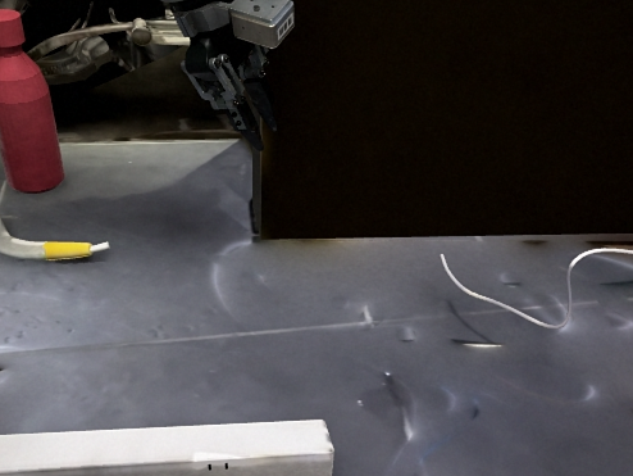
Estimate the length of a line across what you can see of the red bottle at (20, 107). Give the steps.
Actual size ~ 17.9 cm
Edge pixels: (6, 47), (42, 192)
Size in pixels = sqrt((42 - 6)**2 + (192 - 47)**2) = 149 px
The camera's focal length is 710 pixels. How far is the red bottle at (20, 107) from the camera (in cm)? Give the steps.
Distance from the camera = focal length * actual size / size in pixels = 710 * 17.9 / 149 = 85.3 cm
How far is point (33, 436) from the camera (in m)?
0.548
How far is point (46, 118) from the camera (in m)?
0.851
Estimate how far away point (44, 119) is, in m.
0.848
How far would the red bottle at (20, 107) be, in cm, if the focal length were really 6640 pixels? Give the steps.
Distance from the camera = focal length * actual size / size in pixels = 6640 * 17.9 / 149 = 797.7 cm
